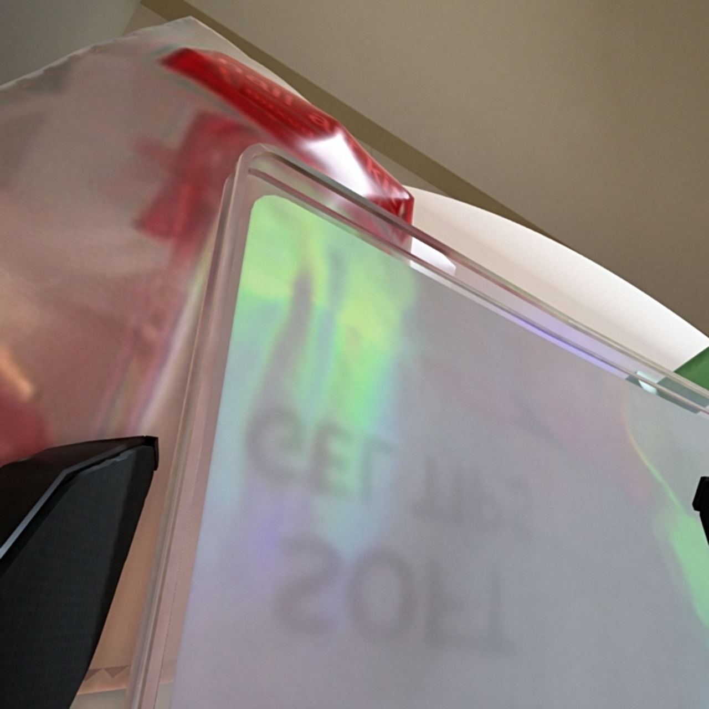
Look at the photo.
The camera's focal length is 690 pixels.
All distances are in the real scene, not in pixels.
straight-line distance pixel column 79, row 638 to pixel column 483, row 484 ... 0.08 meters
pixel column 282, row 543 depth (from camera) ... 0.10 meters
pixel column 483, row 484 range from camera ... 0.13 meters
